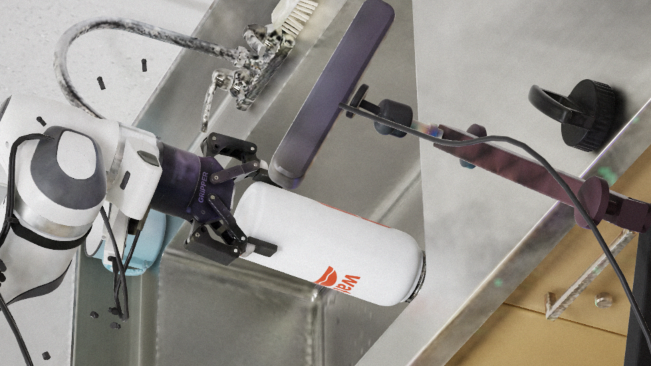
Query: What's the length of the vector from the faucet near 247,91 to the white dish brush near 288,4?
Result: 0.17 m
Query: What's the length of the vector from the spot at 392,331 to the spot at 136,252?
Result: 0.90 m
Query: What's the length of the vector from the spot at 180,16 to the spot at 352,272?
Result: 0.65 m
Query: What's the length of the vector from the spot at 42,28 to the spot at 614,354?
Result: 1.03 m
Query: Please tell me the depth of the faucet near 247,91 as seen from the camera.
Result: 3.36 m
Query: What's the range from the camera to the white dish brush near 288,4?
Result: 3.25 m
